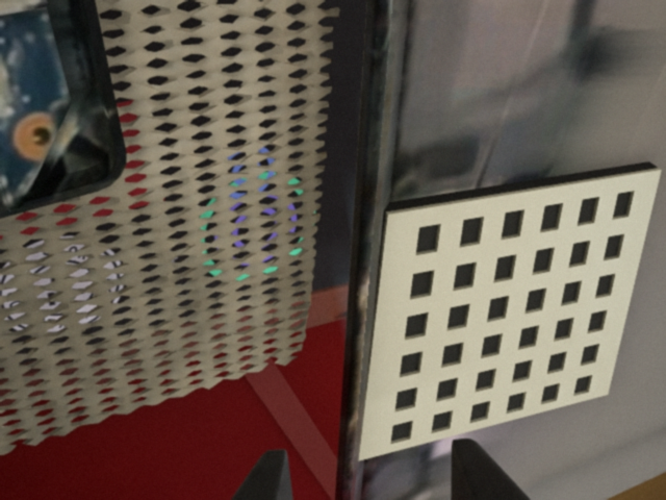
Question: How big is the sideways gap from the hand to the woven mat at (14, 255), and which way?
Options: 0.06 m to the right | 0.06 m to the left
Answer: 0.06 m to the left

Question: How big is the sideways gap from the hand to pixel (548, 458), and which way?
Options: 0.07 m to the right | 0.07 m to the left
Answer: 0.07 m to the right

Question: How big is the sideways gap from the hand to pixel (185, 122), and which way?
Options: 0.03 m to the right | 0.03 m to the left
Answer: 0.03 m to the left

Question: How big is the sideways gap from the hand to pixel (545, 304), and which way?
Options: 0.05 m to the left | 0.05 m to the right
Answer: 0.05 m to the right

